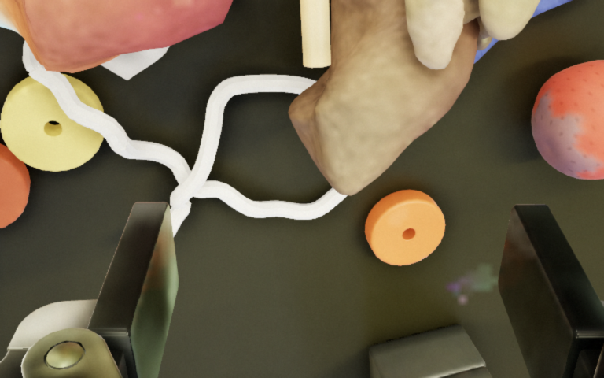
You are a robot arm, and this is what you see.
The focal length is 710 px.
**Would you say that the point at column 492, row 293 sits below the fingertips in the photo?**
Yes.

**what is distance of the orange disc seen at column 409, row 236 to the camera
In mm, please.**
318 mm.

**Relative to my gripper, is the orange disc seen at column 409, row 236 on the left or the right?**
Right.

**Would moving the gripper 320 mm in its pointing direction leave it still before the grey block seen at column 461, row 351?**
no

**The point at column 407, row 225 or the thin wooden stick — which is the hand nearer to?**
The nearer one: the thin wooden stick.

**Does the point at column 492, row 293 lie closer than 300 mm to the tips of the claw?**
yes

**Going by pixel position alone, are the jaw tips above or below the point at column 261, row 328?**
The jaw tips appear above the point at column 261, row 328 in the picture.

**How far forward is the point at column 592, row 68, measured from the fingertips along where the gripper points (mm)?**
Approx. 136 mm.

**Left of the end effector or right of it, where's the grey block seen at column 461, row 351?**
Hmm, right.

